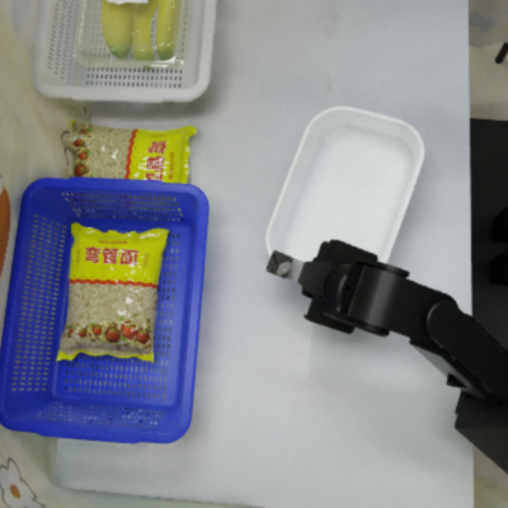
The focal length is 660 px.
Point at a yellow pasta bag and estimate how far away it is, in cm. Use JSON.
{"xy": [118, 314], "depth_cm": 94.8}
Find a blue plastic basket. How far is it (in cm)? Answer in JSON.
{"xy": [197, 213], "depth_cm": 90.3}
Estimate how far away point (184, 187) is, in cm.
91.1
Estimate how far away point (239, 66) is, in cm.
105.2
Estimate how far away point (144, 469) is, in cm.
94.9
